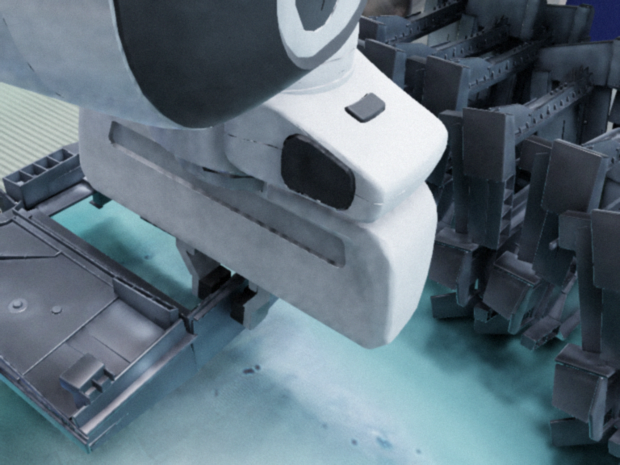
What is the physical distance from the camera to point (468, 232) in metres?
0.347

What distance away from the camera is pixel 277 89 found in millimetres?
138

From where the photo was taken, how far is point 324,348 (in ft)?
1.273

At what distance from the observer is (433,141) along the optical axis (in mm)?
233

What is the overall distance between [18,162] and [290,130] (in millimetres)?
407

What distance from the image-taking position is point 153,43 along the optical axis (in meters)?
0.108

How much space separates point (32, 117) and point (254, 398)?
39.1 cm

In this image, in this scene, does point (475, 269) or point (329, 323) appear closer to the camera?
point (329, 323)

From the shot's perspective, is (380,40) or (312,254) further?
(380,40)

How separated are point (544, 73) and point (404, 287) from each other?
26.9 cm

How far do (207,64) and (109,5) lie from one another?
0.022 m

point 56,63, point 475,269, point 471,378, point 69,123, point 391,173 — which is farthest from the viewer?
point 69,123

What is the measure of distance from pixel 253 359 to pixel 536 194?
20.0 centimetres

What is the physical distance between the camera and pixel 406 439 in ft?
1.140

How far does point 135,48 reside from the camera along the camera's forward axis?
0.107 metres

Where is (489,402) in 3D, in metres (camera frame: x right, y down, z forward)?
(0.115, 0.109, 0.373)

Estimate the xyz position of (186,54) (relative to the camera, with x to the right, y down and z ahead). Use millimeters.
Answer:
(-24, -34, 112)

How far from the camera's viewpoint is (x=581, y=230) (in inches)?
11.37

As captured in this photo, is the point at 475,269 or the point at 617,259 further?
the point at 475,269

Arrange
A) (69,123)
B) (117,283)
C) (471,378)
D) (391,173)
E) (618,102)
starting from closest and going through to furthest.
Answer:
1. (391,173)
2. (117,283)
3. (471,378)
4. (618,102)
5. (69,123)

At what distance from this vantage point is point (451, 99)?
1.158ft

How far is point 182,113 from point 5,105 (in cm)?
54.6

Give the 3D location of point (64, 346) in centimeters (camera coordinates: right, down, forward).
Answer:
(-12.3, 5.7, 29.0)
